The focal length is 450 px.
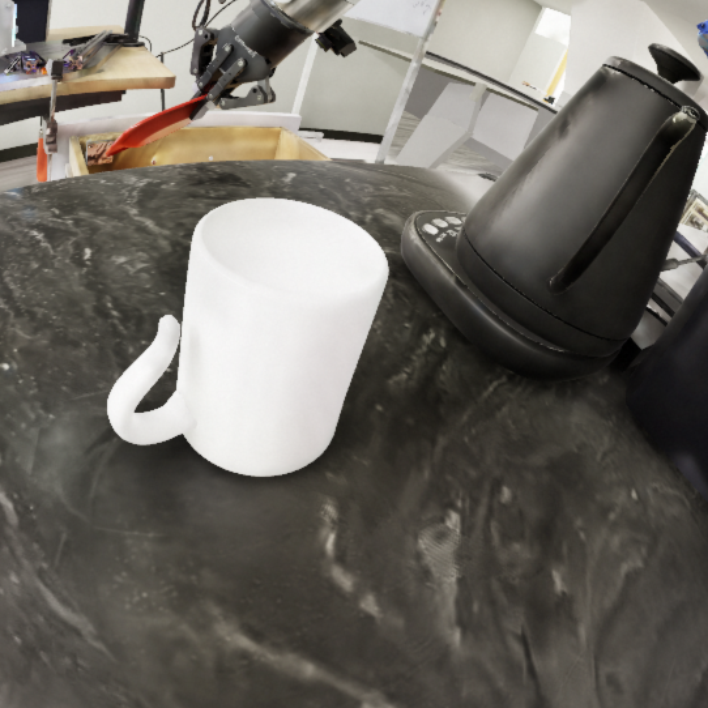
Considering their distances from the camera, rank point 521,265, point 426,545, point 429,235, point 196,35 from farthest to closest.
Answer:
1. point 196,35
2. point 429,235
3. point 521,265
4. point 426,545

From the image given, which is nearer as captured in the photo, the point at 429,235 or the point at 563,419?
the point at 563,419

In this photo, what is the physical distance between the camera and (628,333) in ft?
0.841

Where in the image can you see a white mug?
(247, 310)

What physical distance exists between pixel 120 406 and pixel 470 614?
15.0 cm

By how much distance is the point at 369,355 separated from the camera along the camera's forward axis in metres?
0.243

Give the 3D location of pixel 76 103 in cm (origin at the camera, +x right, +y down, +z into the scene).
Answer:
(-41.2, -39.4, 52.7)

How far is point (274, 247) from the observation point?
13.8cm

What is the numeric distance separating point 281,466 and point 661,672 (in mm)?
212

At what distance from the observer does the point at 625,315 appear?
0.789 feet

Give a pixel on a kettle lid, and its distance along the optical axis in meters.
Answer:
[673,62], 0.178 meters

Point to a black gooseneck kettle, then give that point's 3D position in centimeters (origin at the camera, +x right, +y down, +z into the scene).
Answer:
(571, 222), at (11.8, -7.5, 22.3)

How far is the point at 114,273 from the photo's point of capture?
23.4cm

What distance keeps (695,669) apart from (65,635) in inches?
11.49

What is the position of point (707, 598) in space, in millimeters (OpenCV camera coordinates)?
(216, 139, 185)

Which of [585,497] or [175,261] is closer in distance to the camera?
[585,497]

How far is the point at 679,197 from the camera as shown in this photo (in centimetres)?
20.5

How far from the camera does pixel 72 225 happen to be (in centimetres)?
25.8

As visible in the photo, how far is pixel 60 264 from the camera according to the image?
0.227 m

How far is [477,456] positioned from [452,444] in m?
0.014
